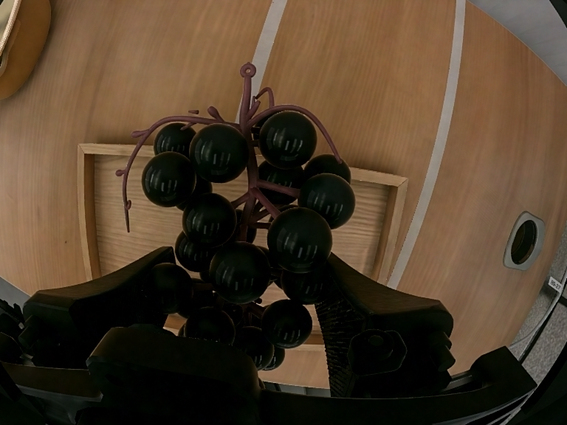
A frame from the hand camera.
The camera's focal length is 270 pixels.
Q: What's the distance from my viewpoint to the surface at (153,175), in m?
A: Around 0.083m.
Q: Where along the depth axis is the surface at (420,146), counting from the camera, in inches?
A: About 7.9in.
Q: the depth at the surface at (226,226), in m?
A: About 0.093m from the camera.
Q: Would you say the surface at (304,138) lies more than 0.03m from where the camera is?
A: Yes
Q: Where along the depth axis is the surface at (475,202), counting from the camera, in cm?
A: Somewhere near 21.5cm.
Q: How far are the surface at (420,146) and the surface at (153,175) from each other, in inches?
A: Roughly 8.0in.
